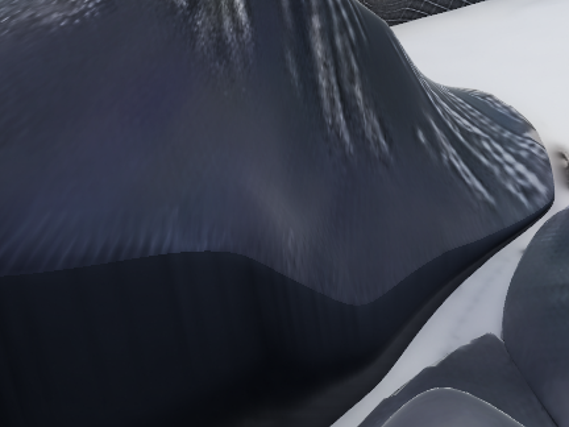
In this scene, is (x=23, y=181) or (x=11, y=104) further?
(x=11, y=104)

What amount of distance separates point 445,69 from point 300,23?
0.308m

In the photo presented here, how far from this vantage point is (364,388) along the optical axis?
0.883m

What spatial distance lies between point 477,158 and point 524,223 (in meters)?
0.103

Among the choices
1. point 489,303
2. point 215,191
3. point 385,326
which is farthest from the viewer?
point 489,303

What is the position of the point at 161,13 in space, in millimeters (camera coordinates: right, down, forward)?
(-103, -166, 1000)

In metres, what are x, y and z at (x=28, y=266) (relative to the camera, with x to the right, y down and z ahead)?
(-0.139, 0.029, 0.659)

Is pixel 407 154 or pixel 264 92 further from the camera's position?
pixel 407 154

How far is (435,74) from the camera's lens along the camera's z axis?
4.597 feet

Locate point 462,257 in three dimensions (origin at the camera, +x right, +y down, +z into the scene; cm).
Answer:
(14.7, 3.6, 98.8)

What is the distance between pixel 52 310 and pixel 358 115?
48.4cm

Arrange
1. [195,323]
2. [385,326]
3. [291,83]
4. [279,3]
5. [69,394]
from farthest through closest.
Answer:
[279,3] > [291,83] > [385,326] > [195,323] > [69,394]

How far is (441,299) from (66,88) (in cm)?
34.8

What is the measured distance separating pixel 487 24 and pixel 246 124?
668 millimetres

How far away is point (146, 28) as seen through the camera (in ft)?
3.168

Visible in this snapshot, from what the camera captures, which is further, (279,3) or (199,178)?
(279,3)

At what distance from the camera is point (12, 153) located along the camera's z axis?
2.418ft

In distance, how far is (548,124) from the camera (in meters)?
1.228

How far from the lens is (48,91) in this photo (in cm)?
81.9

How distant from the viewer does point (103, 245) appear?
0.700m

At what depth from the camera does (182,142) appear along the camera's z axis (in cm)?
84.3

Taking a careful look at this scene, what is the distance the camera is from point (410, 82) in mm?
1198

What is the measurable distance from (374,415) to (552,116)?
1.731 ft
